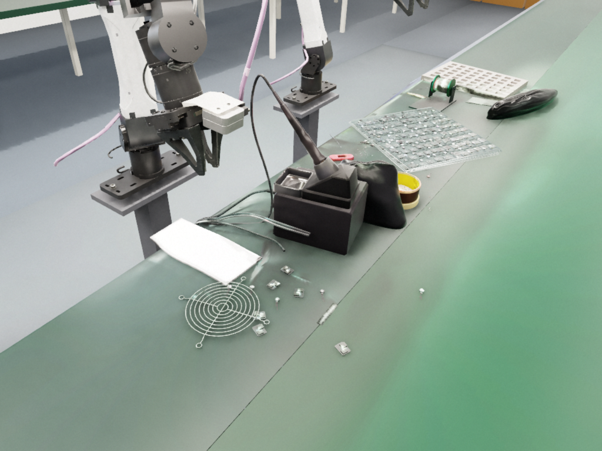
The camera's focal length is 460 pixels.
how far is the black soldering iron stand located at [333, 192] from the point at [336, 299] in real life
I need it in cm.

about 18.1 centimetres

Range to the black soldering iron stand located at [333, 192]? I need it in cm.

about 79.2 centimetres

Quick one: depth of the point at [413, 308]? I need it in cm.

about 74.7 centimetres

Tell me the distance from the viewpoint to the white paper sheet located at [234, 261]. I need it in cm.

about 81.6 centimetres

What depth would a depth sensor at the camera report for the black plastic bag located at [502, 112]? I need it in cm.

about 134.4 centimetres

Tell me how far into the scene the point at [147, 37] sits, measured from the camera. I need it in cm.

about 56.6 centimetres

